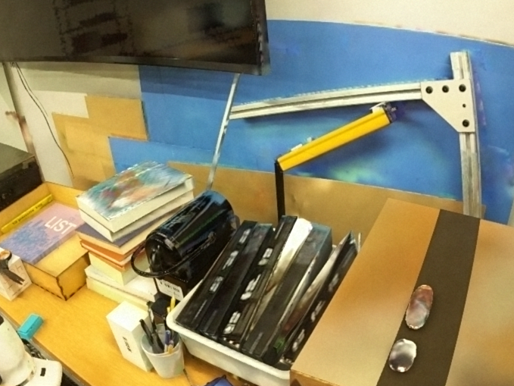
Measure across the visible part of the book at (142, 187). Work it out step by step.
Real size ≈ 23.2 cm
Endpoints: (91, 216), (176, 169)
Apparent size = √((176 - 91)² + (216 - 169)²) = 97 px
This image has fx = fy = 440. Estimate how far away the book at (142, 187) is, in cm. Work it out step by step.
Distance = focal length · real size / apparent size = 440 · 23.2 / 97 = 105.2 cm
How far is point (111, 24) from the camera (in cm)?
117.8
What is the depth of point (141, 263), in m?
1.010
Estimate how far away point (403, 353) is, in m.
0.440
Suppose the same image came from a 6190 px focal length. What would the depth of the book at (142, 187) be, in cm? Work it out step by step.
Distance = focal length · real size / apparent size = 6190 · 23.2 / 97 = 1480.5 cm
